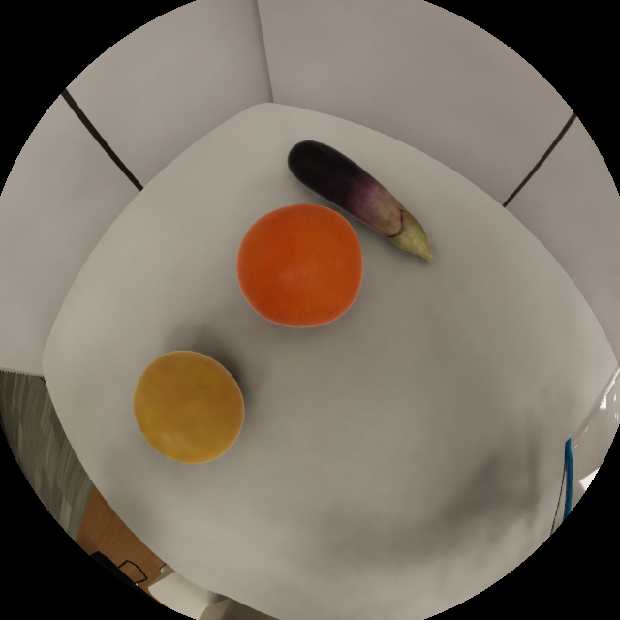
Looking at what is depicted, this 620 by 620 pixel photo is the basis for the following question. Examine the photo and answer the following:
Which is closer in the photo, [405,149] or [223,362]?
[223,362]

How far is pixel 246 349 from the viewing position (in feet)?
0.544

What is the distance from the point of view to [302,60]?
0.180m

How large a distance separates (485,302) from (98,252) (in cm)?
46.0

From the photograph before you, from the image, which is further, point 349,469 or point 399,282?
point 399,282

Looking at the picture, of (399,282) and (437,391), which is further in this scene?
(399,282)

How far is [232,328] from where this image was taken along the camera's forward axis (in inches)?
6.72

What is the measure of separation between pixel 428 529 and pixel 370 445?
0.115 m

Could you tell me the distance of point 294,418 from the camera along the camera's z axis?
15.0 cm

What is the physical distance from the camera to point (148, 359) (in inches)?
6.59

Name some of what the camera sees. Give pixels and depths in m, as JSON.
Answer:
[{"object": "dark purple eggplant", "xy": [357, 183], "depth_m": 0.156}, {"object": "yellow pear", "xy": [177, 411], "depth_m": 0.091}, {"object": "orange fruit", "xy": [295, 244], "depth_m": 0.101}]

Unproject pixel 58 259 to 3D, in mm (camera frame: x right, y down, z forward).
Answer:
(-344, -70, 167)

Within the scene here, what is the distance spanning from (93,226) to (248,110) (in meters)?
0.302

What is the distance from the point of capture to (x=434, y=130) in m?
0.190

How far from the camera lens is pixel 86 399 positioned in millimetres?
158

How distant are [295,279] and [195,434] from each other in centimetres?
9.2

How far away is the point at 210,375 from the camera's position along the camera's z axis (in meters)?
0.120

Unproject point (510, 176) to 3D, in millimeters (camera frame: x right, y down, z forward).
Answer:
(243, -162, 165)
